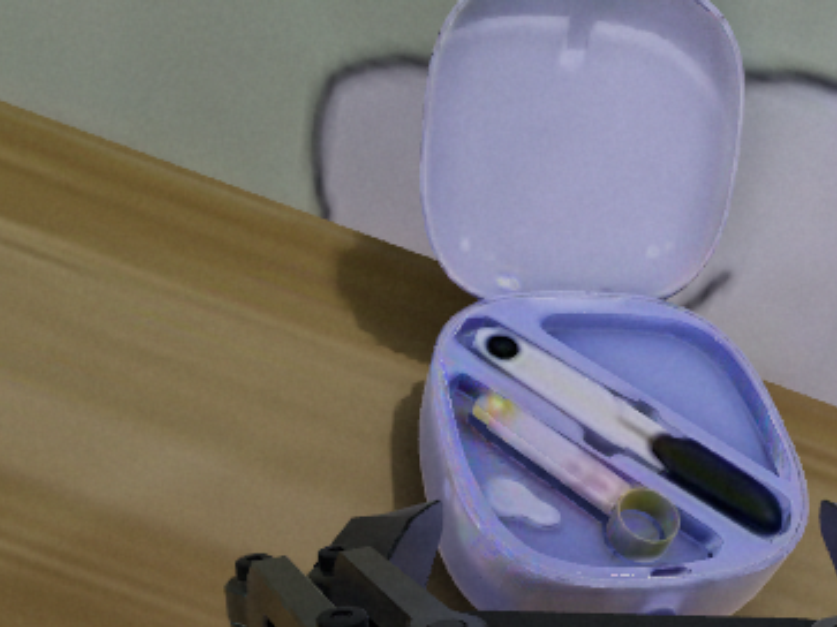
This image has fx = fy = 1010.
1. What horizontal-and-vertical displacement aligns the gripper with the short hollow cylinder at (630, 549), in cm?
0.2 cm right, then 2.9 cm down
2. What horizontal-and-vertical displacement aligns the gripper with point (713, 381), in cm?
3.3 cm right, then 0.8 cm up
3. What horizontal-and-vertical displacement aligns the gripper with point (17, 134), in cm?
24.2 cm left, then 9.7 cm up
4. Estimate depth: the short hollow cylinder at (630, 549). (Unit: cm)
29.6 cm
